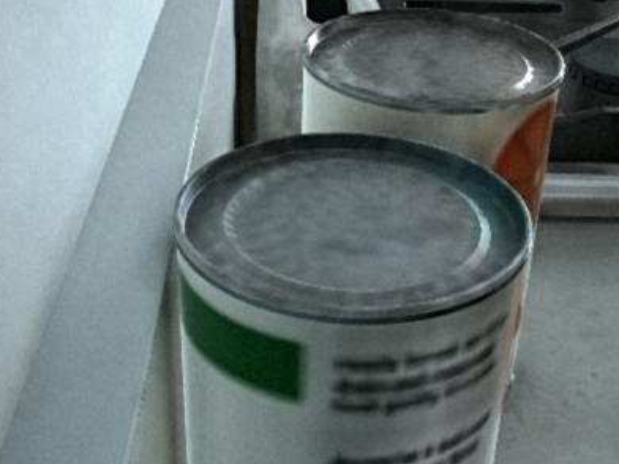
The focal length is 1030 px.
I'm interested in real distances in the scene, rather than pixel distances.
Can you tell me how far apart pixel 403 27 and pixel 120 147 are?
10.5 cm

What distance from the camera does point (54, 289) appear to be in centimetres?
19.8

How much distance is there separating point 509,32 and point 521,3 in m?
0.245

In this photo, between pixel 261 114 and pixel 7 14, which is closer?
pixel 7 14

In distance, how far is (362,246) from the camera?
20.3cm

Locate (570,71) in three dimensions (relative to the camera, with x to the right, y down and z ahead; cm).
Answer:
(14.6, -9.0, 57.1)

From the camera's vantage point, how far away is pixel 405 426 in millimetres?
195

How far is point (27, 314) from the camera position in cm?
17.9

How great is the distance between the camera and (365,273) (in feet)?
0.641

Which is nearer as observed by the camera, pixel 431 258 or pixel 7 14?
pixel 7 14

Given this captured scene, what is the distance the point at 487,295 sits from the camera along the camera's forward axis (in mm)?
188

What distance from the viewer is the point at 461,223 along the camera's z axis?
0.213 metres

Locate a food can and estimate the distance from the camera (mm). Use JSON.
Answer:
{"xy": [378, 351], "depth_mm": 184}

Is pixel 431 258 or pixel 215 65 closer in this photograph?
pixel 431 258

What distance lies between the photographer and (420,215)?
0.215 metres

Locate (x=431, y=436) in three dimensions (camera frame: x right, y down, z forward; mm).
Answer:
(24, 40, 199)

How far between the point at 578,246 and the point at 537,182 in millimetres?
137

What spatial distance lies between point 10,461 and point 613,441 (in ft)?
0.700
